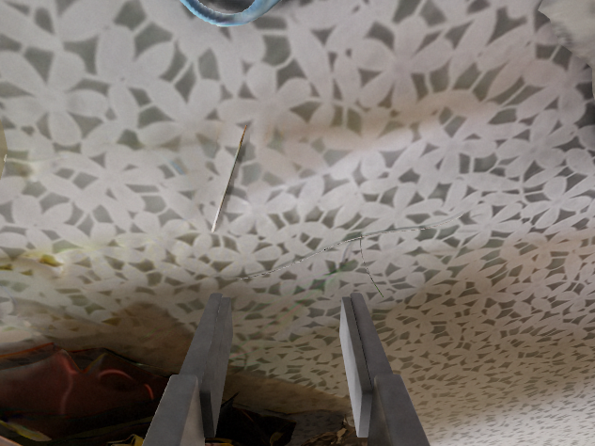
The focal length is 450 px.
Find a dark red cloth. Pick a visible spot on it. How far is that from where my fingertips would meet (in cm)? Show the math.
Where the fingertips would meet: pixel (286, 316), depth ≈ 16.6 cm
Dark red cloth: pixel (22, 393), depth ≈ 24.6 cm
Ahead = object depth − fingertip depth = 24.6 − 16.6 = 8.0 cm
Right of the fingertips ≈ -14.6 cm
Down from the fingertips ≈ 5.6 cm
Distance = √(ahead² + right² + down²) = √(8.0² + (-14.6)² + 5.6²) = 17.6 cm
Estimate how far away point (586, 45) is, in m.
0.147
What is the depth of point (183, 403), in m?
0.107
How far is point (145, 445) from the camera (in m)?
0.097
